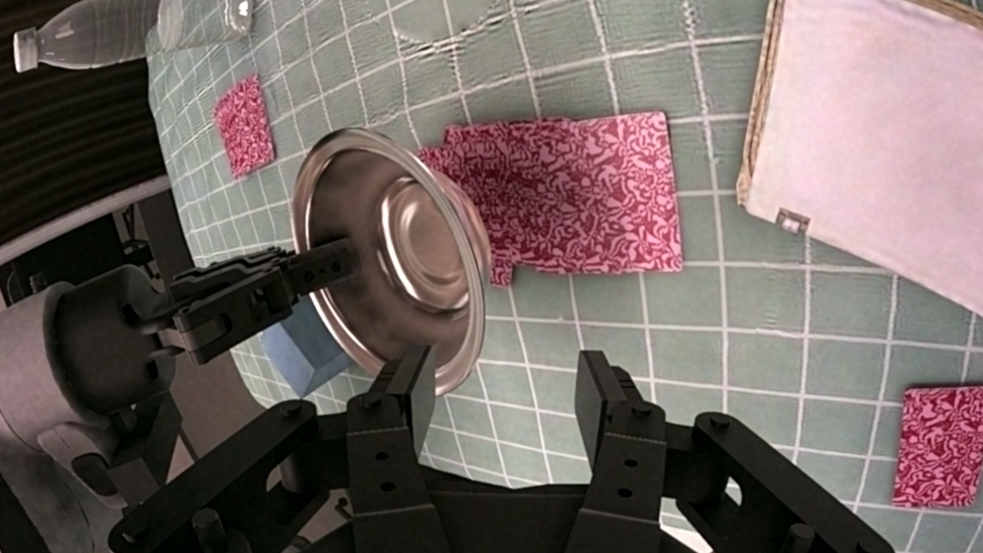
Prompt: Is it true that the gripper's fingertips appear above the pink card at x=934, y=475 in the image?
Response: yes

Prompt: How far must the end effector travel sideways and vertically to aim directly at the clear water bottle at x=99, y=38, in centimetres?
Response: 31.2 left, 20.0 up

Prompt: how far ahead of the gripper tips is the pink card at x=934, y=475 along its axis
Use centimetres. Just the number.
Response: 3.0

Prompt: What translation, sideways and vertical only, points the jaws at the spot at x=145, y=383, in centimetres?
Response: 18.7 left, 2.7 down

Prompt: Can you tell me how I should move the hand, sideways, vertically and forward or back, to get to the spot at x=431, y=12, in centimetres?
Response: 4.7 left, 16.6 up, 18.1 forward

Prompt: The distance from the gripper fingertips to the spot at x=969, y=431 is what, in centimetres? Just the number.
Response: 26.0

